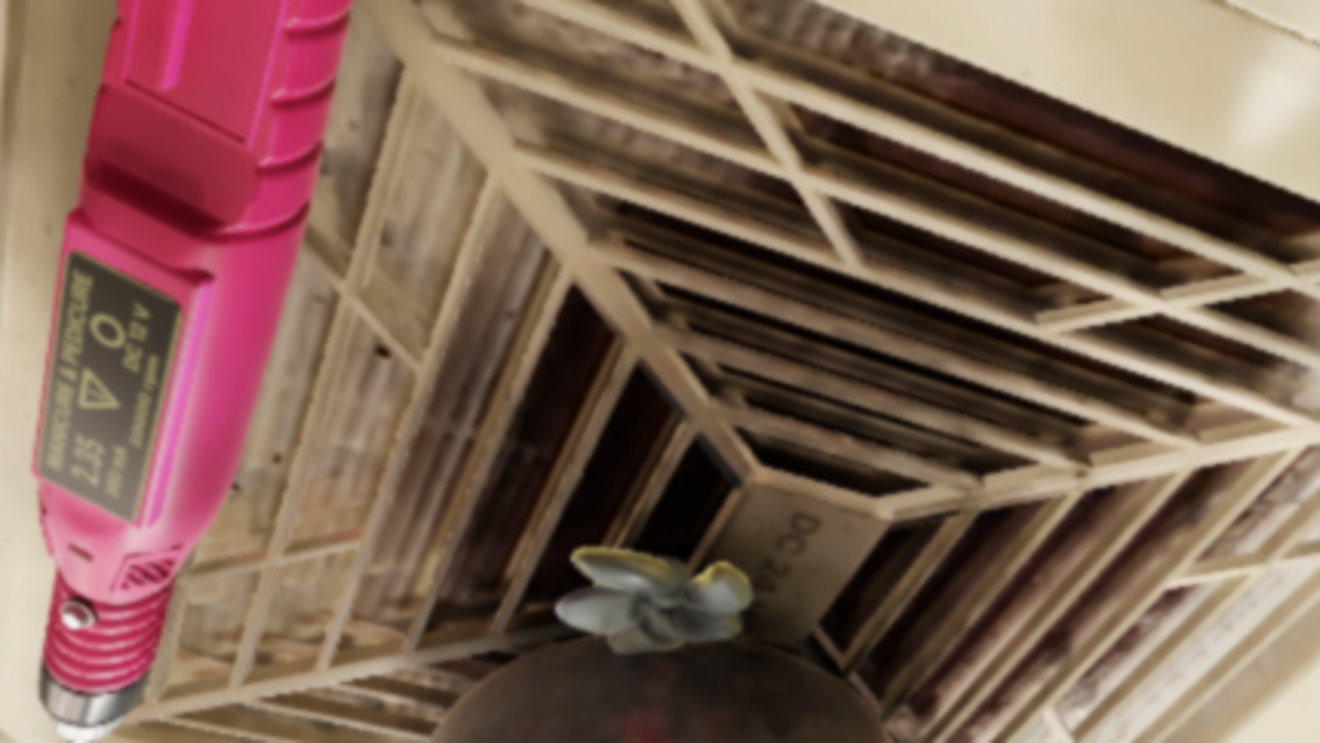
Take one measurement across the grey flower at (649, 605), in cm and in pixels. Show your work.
True span ≈ 2.4 cm
Endpoints: (568, 595), (739, 616)
Span in pixels = sqrt((739 - 568)^2 + (616 - 595)^2) = 172 px
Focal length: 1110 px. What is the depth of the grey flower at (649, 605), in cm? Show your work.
Depth = focal length * true span / span in pixels = 1110 * 2.4 / 172 = 15.5 cm
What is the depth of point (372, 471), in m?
0.162
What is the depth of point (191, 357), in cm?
11.0
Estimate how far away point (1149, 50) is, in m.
0.118
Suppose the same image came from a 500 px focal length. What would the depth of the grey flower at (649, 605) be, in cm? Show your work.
Depth = focal length * true span / span in pixels = 500 * 2.4 / 172 = 7.0 cm
